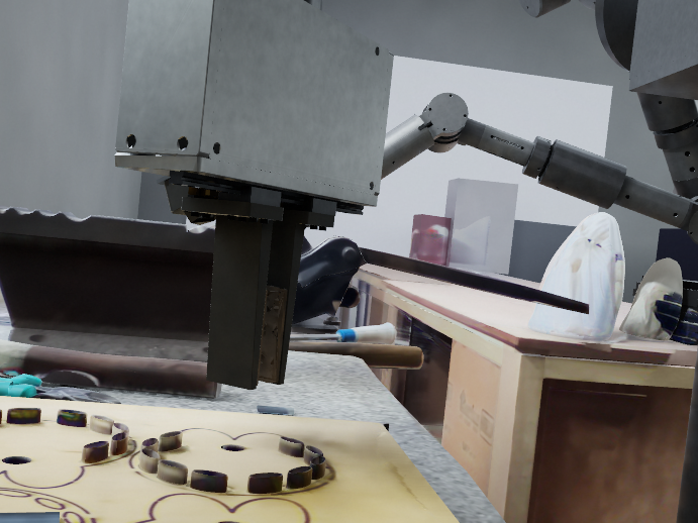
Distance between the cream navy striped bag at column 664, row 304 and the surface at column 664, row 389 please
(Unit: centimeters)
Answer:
About 19.7 cm.
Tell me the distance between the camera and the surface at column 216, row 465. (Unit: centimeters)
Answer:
About 32.8 cm.
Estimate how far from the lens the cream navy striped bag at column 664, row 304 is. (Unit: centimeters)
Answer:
About 180.7 cm.
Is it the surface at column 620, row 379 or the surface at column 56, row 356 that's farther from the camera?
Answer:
The surface at column 620, row 379.
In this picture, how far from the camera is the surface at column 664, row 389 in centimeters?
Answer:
About 173.3 cm.
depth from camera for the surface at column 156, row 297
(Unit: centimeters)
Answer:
About 67.1 cm.
